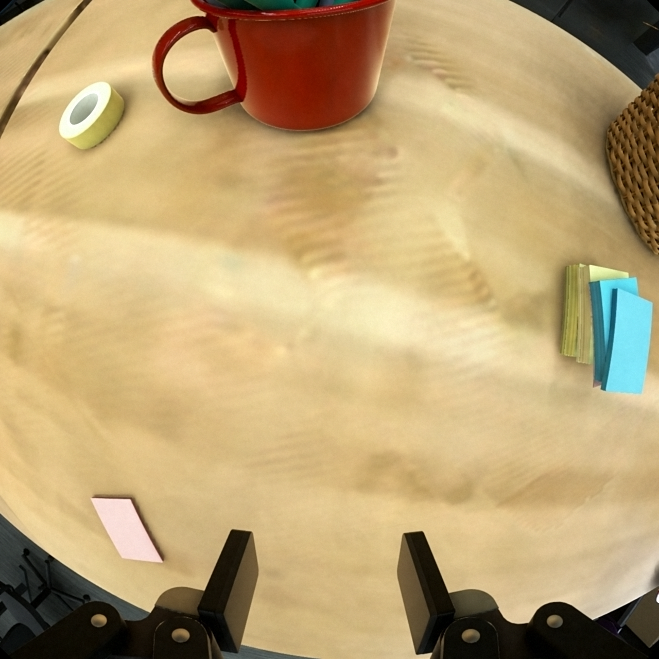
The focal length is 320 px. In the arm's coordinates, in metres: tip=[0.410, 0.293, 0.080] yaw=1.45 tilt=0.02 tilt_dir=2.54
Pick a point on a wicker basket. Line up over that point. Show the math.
Wicker basket: at (638, 157)
Going straight down, the gripper lands at: (326, 470)
Error right in the picture ≈ 0.198 m
Error up in the picture ≈ 0.183 m
Picture right, in the arm's axes = (cos(yaw), sin(yaw)) = (cos(1.45), sin(1.45)) = (0.121, 0.993)
Picture up, in the arm's axes = (-sin(yaw), cos(yaw)) = (-0.993, 0.121)
Move = error right * picture right + error up * picture up = 0.198 * (0.121, 0.993) + 0.183 * (-0.993, 0.121) = (-0.158, 0.219) m
Goal = tip + move = (0.410, 0.293) + (-0.158, 0.219) = (0.252, 0.512) m
Length of the move = sqrt((-0.158)^2 + 0.219^2) = 0.270 m
Lined up before the move (within 0.02 m)? 0.270 >= 0.02, so no
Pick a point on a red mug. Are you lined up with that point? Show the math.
Red mug: at (294, 83)
Going straight down, the gripper lands at: (326, 470)
Error right in the picture ≈ -0.014 m
Error up in the picture ≈ 0.173 m
Picture right, in the arm's axes = (cos(yaw), sin(yaw)) = (cos(1.45), sin(1.45)) = (0.121, 0.993)
Picture up, in the arm's axes = (-sin(yaw), cos(yaw)) = (-0.993, 0.121)
Move = error right * picture right + error up * picture up = -0.014 * (0.121, 0.993) + 0.173 * (-0.993, 0.121) = (-0.173, 0.007) m
Goal = tip + move = (0.410, 0.293) + (-0.173, 0.007) = (0.237, 0.300) m
Length of the move = sqrt((-0.173)^2 + 0.007^2) = 0.173 m
Lined up (within 0.02 m)? 0.173 >= 0.02, so no
